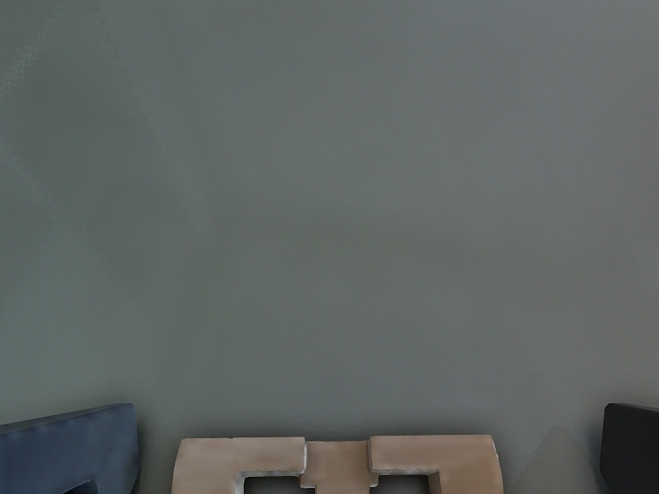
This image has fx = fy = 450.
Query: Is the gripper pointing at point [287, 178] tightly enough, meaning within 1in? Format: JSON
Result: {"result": false}
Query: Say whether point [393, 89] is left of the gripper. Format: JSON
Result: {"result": false}
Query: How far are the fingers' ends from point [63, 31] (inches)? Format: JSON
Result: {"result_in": 6.6}
